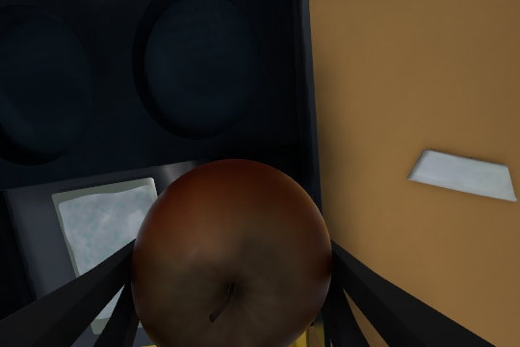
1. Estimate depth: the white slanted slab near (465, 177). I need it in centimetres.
Around 20.7 centimeters.
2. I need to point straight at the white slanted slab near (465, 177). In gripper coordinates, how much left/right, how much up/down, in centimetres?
20.4 centimeters right and 2.4 centimeters down.
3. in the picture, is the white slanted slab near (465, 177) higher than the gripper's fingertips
Yes.
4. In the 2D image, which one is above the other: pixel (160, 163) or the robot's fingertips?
Pixel (160, 163).
